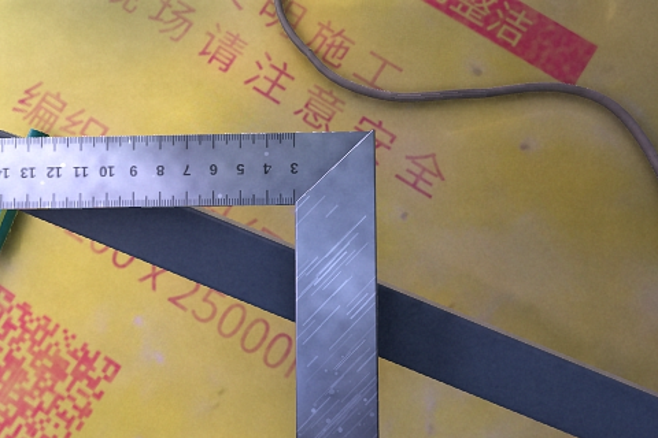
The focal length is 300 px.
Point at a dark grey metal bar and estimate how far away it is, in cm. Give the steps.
Position in the image: (584, 392)
Edges: (571, 435), (598, 368)
Size in the image = √((598 - 571)² + (435 - 368)²) = 72 px
Actual size ≈ 3.1 cm
Distance from the camera = focal length × actual size / size in the image = 300 × 3.1 / 72 = 12.9 cm
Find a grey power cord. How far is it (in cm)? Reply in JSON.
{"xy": [328, 73], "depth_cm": 23.8}
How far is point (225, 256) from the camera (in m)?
0.129
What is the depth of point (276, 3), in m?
0.241
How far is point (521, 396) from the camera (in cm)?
12.9
